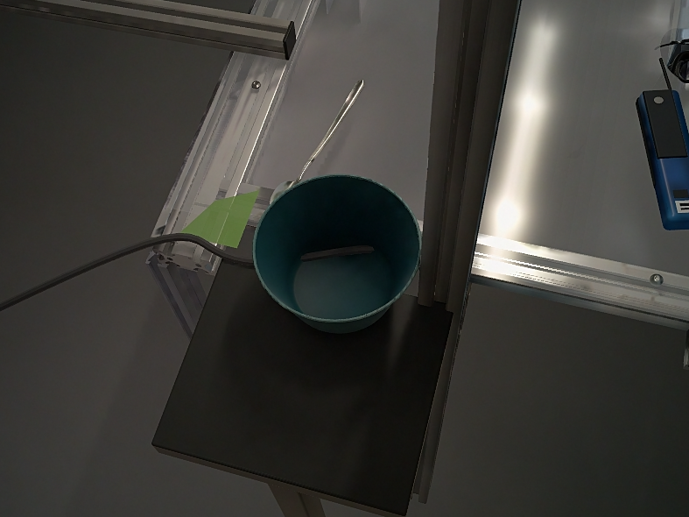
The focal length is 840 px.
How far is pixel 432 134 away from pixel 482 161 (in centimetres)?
3.8

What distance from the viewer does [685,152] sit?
0.79 meters

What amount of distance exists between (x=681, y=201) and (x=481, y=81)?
0.37m

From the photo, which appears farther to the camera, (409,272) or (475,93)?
(409,272)

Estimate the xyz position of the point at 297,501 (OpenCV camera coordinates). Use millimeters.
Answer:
(-43, 222, 768)

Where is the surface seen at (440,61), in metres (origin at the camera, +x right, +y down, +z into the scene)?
(0.054, -0.110, 0.473)

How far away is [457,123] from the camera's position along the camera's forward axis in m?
0.54

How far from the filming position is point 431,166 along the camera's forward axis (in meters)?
0.56

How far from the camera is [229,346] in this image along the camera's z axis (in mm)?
742

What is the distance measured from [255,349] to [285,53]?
331 millimetres

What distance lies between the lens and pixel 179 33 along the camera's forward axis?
91.3 centimetres

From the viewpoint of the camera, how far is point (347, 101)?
2.831 ft

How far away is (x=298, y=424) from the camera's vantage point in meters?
0.71

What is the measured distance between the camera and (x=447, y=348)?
0.82m

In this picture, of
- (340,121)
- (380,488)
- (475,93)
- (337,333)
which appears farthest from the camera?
(340,121)

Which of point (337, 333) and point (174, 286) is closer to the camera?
point (337, 333)

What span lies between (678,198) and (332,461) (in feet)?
1.27
